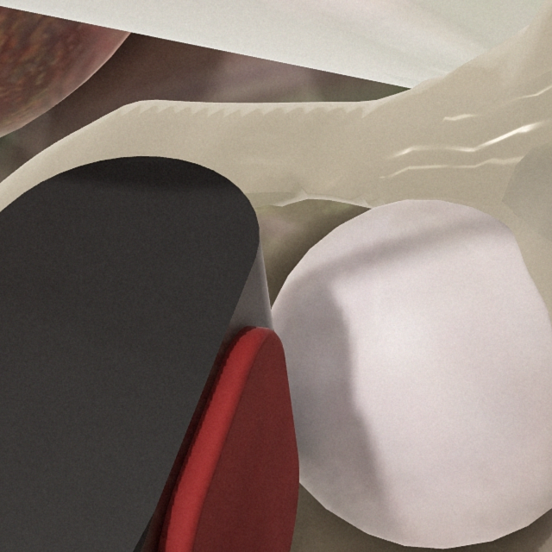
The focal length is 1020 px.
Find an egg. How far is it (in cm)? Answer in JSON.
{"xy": [441, 447], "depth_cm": 11.1}
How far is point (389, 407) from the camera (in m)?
0.111
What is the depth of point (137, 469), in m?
0.075
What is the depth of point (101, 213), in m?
0.094
